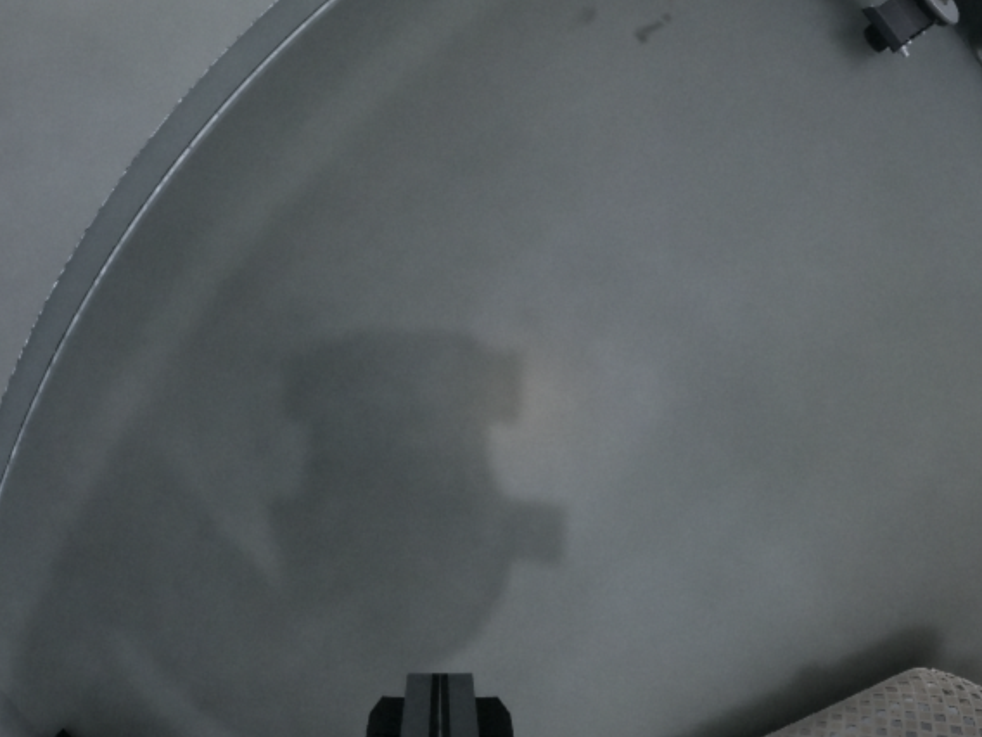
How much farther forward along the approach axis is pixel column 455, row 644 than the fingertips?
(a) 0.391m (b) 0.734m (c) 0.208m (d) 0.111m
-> d
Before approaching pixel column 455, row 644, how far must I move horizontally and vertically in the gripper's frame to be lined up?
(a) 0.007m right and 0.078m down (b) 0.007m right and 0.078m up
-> a
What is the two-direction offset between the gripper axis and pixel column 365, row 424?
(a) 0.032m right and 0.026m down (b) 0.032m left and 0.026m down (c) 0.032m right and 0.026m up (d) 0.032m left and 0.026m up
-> d
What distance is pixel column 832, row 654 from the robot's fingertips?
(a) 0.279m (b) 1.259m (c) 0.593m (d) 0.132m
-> a
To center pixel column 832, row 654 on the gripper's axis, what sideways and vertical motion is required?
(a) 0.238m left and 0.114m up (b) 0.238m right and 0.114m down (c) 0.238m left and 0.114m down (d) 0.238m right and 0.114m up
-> b
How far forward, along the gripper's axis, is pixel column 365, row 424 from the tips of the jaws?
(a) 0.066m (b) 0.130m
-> b
